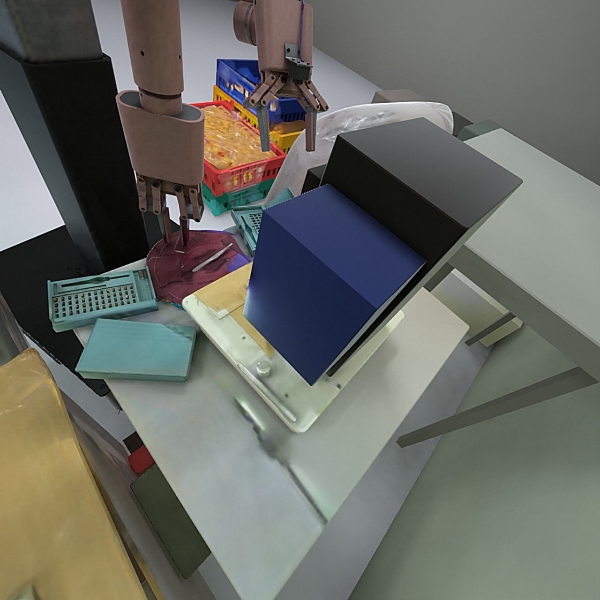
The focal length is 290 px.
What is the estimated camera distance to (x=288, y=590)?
0.831m

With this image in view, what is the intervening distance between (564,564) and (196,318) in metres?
0.715

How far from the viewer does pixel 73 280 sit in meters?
0.387

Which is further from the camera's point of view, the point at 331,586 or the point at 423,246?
the point at 331,586

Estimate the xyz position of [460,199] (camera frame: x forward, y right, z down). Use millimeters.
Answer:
(192, 107, -67)

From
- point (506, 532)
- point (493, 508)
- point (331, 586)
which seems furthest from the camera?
point (331, 586)

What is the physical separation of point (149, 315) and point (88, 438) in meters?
0.295

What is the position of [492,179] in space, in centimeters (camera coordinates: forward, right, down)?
(22.9, 15.3, -9.6)

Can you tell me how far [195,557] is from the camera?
524mm

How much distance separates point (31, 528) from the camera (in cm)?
35.2

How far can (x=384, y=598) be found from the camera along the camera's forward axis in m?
0.738

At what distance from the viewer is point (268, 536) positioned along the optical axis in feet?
0.979

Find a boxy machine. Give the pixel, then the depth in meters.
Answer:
(303, 354), 0.236 meters

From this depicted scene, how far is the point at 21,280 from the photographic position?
81.9 centimetres

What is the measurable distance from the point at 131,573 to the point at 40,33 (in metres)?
0.744

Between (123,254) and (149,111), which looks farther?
(123,254)

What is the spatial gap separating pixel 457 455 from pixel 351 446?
2.870 feet

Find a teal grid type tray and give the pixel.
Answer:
(60, 290)

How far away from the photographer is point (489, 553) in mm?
602
